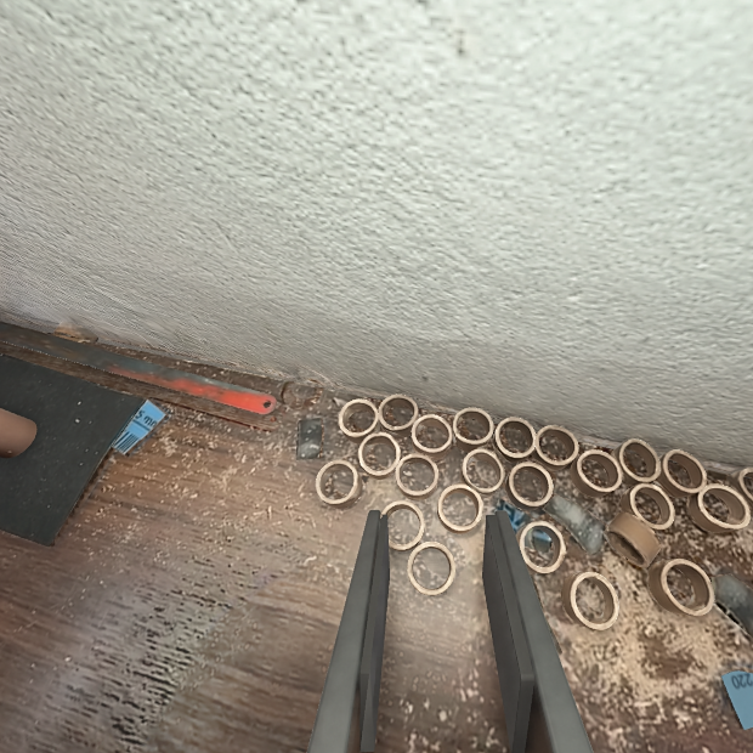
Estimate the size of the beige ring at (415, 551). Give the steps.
Physical size ≈ 2.0 cm
Opposite edges: (413, 550), (449, 586)
Apparent size = √((449 - 413)² + (586 - 550)²) = 51 px
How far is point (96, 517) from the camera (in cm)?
19.3
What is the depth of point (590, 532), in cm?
18.5
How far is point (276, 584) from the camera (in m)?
0.179
